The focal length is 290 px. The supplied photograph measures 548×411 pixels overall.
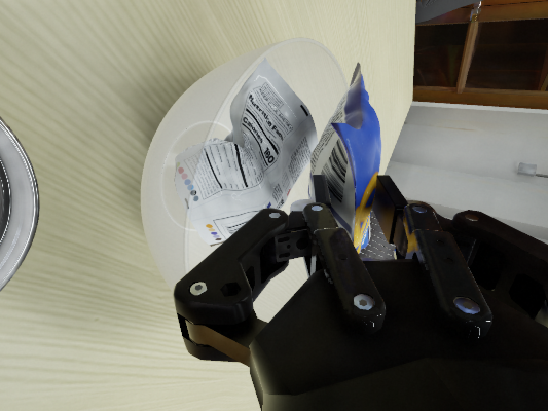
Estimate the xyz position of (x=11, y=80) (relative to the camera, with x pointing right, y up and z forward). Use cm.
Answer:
(-11.7, 5.6, 13.1)

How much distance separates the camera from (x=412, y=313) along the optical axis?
80 millimetres

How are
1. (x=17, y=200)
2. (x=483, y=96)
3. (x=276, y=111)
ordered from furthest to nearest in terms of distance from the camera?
1. (x=483, y=96)
2. (x=276, y=111)
3. (x=17, y=200)

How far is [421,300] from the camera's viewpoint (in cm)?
8.4

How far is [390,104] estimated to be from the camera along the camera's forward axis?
2.248 feet

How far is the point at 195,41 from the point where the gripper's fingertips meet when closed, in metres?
0.149

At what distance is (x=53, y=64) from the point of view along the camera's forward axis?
0.466ft

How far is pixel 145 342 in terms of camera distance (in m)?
0.235

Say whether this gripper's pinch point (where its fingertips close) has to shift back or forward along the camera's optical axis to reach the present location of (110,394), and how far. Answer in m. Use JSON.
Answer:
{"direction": "forward", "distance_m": 0.047}

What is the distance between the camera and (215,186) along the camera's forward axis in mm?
202

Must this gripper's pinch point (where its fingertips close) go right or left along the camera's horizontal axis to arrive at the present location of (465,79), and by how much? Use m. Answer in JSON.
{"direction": "right", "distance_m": 0.814}

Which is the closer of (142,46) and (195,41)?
(142,46)

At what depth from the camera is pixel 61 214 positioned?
0.161 meters

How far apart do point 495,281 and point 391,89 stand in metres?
0.642

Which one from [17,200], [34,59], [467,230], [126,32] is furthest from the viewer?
[126,32]

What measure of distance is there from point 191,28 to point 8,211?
185 mm

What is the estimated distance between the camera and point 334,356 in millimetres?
69

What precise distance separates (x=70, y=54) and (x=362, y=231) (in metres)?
0.179

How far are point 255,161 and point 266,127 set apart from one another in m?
0.024

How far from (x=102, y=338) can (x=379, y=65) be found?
0.593 m

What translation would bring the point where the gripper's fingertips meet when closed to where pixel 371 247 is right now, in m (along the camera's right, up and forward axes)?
(0.282, -0.147, 0.803)

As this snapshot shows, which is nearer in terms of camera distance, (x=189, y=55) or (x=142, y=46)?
(x=142, y=46)

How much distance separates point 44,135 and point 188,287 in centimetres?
12.2

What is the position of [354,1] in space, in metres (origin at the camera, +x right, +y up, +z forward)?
(0.109, 0.276, 0.397)

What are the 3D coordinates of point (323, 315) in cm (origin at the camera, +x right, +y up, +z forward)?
(1.4, -3.0, 8.1)

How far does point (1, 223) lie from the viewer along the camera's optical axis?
61 mm

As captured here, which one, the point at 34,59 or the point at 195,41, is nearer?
the point at 34,59
